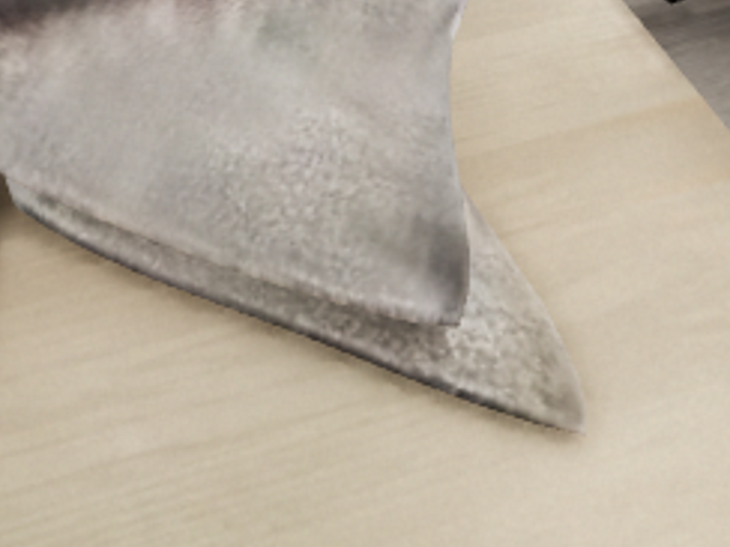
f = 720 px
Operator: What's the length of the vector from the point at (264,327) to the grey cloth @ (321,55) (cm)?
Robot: around 9.0 centimeters
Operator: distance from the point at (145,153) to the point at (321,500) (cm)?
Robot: around 12.3 centimeters
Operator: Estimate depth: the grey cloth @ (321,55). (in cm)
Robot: around 24.6 centimeters
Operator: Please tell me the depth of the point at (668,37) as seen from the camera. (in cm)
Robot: around 170.0 centimeters
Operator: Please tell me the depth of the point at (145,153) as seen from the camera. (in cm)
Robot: around 23.8 centimeters
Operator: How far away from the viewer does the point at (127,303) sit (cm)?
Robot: around 23.8 centimeters
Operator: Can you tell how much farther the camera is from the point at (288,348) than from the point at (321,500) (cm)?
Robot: around 3.0 centimeters
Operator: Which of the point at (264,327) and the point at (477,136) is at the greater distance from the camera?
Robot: the point at (477,136)
